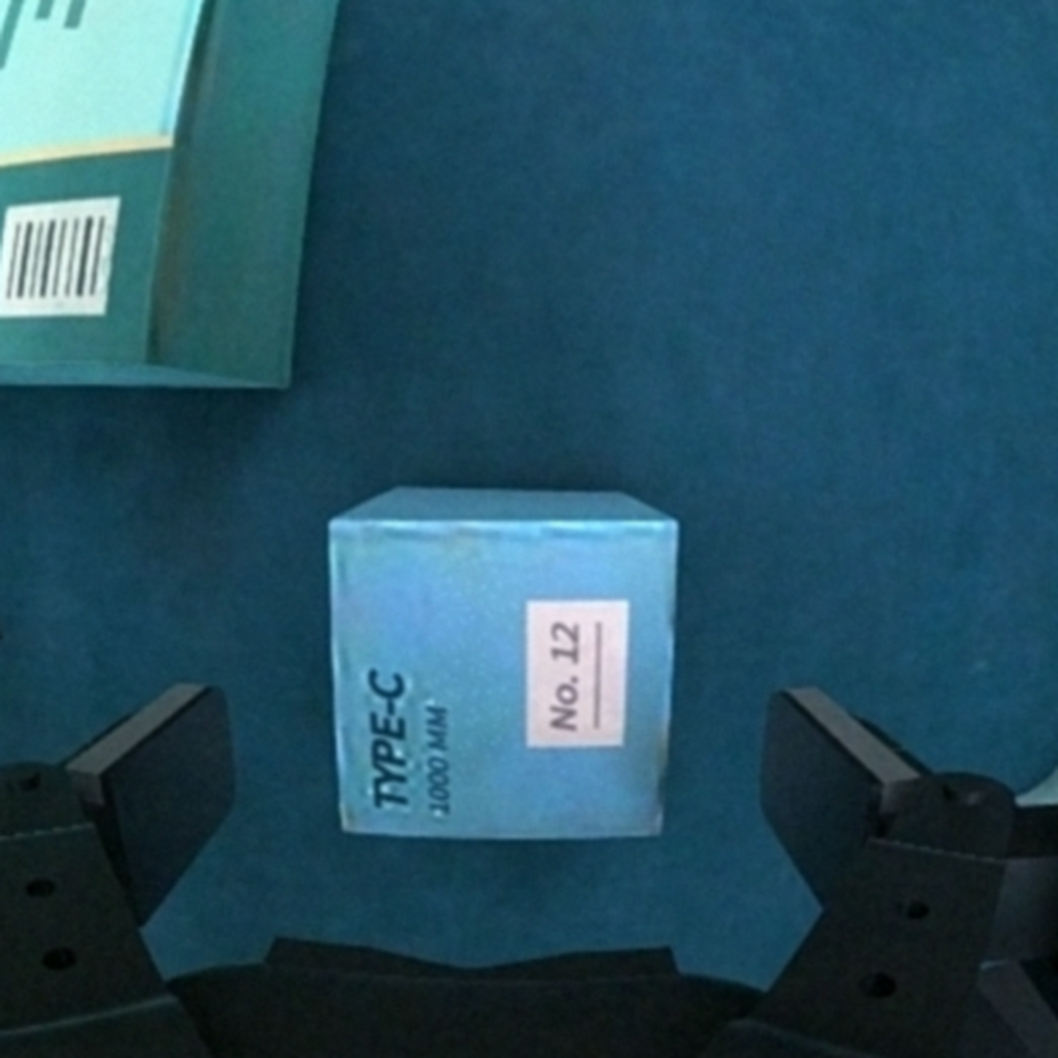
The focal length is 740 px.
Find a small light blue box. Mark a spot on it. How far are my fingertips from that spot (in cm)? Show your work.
Where the fingertips would meet: at (495, 742), depth ≈ 11.3 cm
Small light blue box: at (524, 594), depth ≈ 14.3 cm
Forward = object depth − fingertip depth = 14.3 − 11.3 = 3.0 cm
Right of the fingertips ≈ 0.5 cm
Down from the fingertips ≈ -1.9 cm
Total distance = √(forward² + right² + down²) = √(3.0² + 0.5² + (-1.9)²) = 3.6 cm
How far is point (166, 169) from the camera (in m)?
0.124
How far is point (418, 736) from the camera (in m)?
0.143
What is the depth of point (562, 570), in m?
0.143
